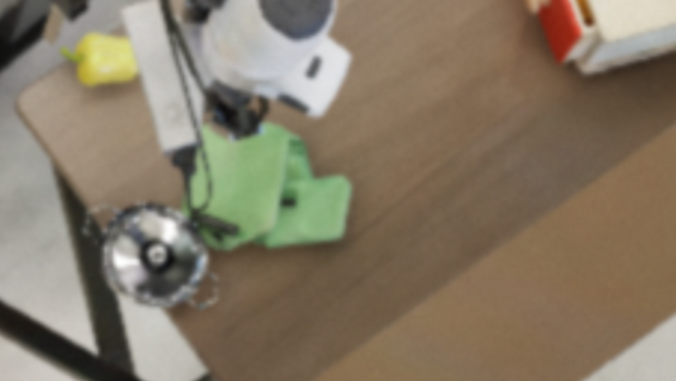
1. Is it more than 7.4 m from the camera to the surface at <507, 153>? Return a boolean.
False
2. From the camera, how far is the yellow bell pepper seen at <117, 55>?
About 4.44 m from the camera.
3. Could you tell me how far apart the surface at <415, 203> and the yellow bell pepper seen at <117, 55> really are?
It comes to 0.32 m.
4. In three-dimensional space, how far apart are the pot lid seen at <150, 260> and the surface at <614, 81>?
Somewhere around 0.51 m.
5. Based on this photo, what's the distance between the surface at <367, 317> and the surface at <638, 209>?
roughly 0.28 m
